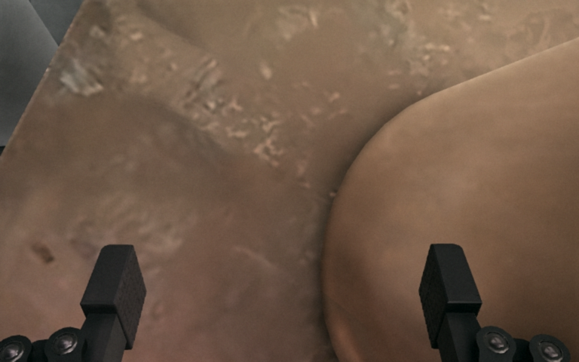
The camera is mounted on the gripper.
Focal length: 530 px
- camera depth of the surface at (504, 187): 15.8 centimeters
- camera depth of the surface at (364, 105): 31.7 centimeters
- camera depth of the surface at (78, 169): 27.4 centimeters
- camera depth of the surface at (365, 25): 31.6 centimeters
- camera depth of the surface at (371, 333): 23.1 centimeters
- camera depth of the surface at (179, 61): 28.7 centimeters
